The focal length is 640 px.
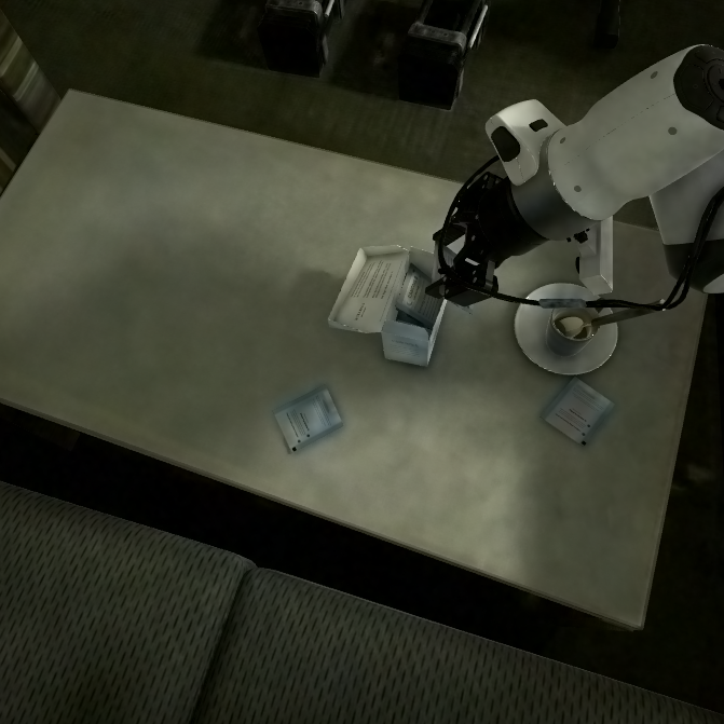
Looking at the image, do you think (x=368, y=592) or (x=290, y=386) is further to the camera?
(x=368, y=592)

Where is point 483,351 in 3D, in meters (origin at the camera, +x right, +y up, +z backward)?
(0.172, 0.015, -0.912)

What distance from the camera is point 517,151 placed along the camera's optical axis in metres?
0.568

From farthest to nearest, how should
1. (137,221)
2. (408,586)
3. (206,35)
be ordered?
1. (206,35)
2. (408,586)
3. (137,221)

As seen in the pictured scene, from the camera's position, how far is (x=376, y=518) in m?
0.837

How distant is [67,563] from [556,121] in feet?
2.596

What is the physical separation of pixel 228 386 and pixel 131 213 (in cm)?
35.1

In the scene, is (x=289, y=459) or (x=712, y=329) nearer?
(x=289, y=459)

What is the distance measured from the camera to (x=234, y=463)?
87.8 cm

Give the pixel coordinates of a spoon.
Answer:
(572, 328)

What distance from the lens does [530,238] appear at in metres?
0.611

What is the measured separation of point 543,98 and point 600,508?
47.20 inches

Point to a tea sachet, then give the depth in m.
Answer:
[301, 429], 0.883 m

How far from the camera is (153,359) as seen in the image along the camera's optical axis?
944 mm

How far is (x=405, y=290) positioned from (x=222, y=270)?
0.291m

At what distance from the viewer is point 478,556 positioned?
0.810 meters

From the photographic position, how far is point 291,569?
4.153 feet

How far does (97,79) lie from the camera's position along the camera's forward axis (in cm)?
178.1

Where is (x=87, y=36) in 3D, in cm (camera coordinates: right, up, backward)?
(-77.6, 92.2, -184.4)
